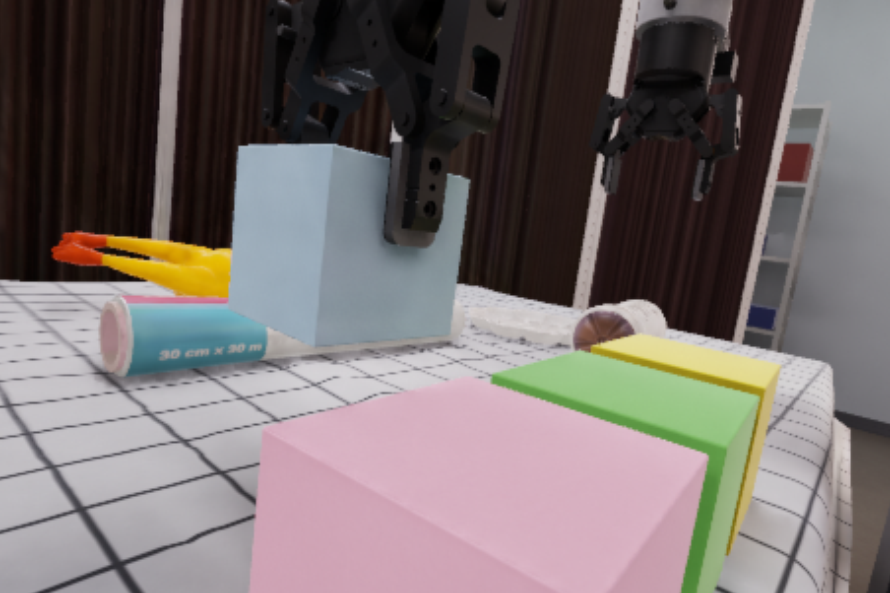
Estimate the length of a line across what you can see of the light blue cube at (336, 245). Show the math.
True span ≈ 9.7 cm
Opposite edges: (232, 239), (460, 254)
Span in the image = √((460 − 232)² + (254 − 239)²) = 228 px
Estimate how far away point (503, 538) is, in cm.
7.5
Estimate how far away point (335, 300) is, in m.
0.186
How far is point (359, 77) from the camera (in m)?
0.219
